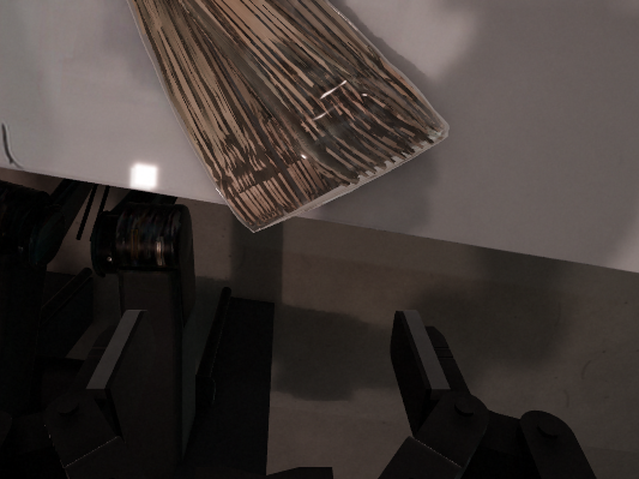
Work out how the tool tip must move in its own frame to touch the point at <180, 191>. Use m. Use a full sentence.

The TCP reaches the point at <180, 191> after a tool-frame translation of 0.080 metres to the left, 0.033 metres down and 0.201 metres forward.

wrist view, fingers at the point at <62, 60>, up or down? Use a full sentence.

In image space, the end effector points at the point at <62, 60> after moving up.

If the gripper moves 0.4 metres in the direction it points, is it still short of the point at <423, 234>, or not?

Nope

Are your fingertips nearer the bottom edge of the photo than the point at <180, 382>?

Nope.

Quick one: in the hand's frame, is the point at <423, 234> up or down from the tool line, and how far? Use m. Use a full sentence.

The TCP, moving up or down in the end effector's frame to center on the point at <423, 234>, needs to go 0.069 metres down.

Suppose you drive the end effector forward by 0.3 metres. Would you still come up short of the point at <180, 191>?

Nope

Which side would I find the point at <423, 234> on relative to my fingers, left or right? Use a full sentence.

Relative to the end effector, the point at <423, 234> falls on the right.

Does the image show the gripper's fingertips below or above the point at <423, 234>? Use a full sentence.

The gripper's fingertips appear below the point at <423, 234> in the image.

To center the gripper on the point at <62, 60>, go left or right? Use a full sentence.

Measured against the claw, the point at <62, 60> lies left.

